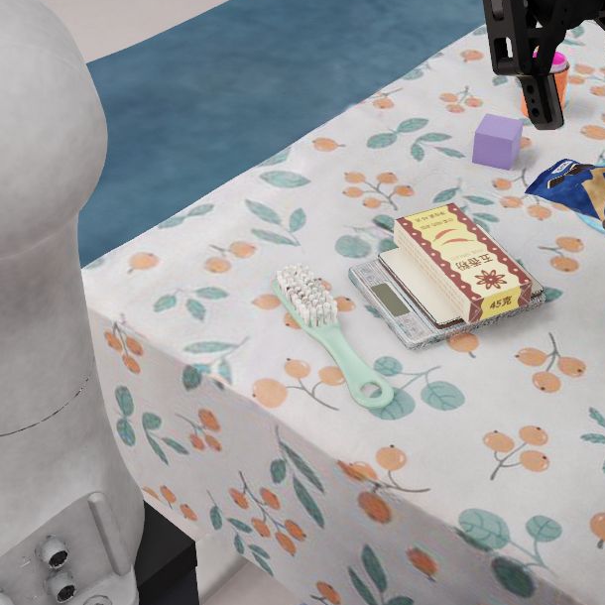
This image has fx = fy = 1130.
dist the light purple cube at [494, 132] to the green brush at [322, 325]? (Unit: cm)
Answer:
29
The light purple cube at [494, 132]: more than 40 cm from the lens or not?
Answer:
Yes.
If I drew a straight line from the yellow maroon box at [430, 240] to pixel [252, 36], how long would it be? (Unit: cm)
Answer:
47
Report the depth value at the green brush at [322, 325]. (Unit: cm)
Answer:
88
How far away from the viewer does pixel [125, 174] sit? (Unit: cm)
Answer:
106
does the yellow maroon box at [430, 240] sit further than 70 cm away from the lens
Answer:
Yes.
